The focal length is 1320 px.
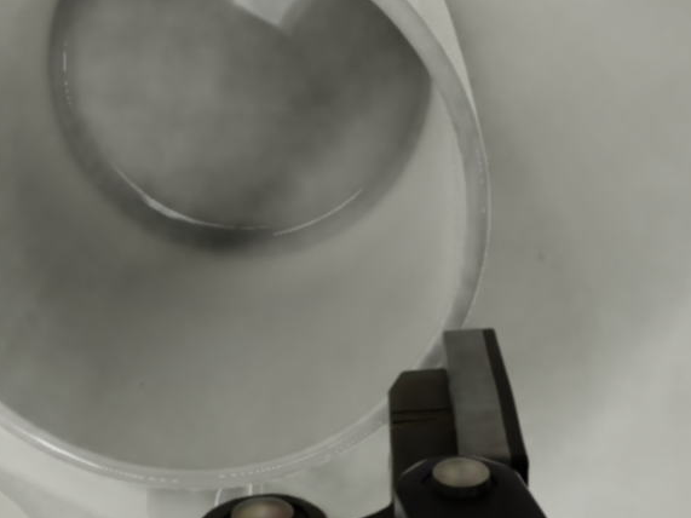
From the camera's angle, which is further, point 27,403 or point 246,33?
point 246,33

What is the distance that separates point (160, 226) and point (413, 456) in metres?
0.135

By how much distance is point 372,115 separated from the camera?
257 mm

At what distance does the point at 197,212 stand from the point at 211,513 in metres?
0.151

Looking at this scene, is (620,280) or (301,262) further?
(620,280)

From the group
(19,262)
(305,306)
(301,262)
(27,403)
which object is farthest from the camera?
(301,262)

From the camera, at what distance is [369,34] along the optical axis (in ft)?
0.824

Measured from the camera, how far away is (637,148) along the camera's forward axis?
0.869ft

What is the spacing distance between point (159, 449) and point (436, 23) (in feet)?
0.235

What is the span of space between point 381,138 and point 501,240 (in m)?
0.035

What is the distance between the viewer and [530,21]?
0.841 feet

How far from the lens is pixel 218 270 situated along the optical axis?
10.01 inches

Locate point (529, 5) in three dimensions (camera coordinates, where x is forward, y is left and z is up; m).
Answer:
(0.255, -0.035, 0.049)

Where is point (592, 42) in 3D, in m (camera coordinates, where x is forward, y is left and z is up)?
(0.258, -0.048, 0.042)

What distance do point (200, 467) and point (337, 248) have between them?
7.6 cm

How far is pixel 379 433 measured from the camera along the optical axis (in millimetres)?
288

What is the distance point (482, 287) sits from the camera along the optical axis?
0.905ft

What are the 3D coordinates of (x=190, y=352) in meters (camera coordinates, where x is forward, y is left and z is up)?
(0.219, 0.026, -0.016)

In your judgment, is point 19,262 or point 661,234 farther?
point 661,234

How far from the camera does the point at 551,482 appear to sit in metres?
0.292

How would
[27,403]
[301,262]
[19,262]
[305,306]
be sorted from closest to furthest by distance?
[27,403] → [19,262] → [305,306] → [301,262]

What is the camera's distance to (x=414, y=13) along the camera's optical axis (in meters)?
0.161
